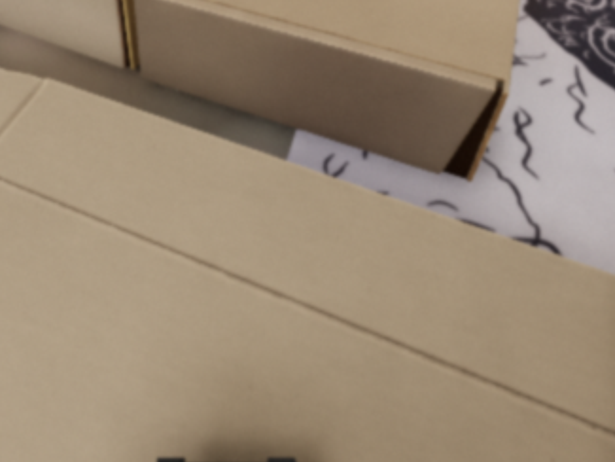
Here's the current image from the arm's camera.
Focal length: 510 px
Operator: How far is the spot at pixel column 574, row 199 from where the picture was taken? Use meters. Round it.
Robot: Approximately 0.20 m.
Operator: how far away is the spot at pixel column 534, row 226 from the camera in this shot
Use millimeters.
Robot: Approximately 193 mm.
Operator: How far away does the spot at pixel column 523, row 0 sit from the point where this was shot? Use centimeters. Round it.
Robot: Approximately 27 cm.
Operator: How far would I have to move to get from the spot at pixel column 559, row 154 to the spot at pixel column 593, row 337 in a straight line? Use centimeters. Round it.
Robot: Approximately 9 cm.
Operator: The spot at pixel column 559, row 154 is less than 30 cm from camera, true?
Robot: Yes.
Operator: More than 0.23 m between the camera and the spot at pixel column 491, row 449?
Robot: No.
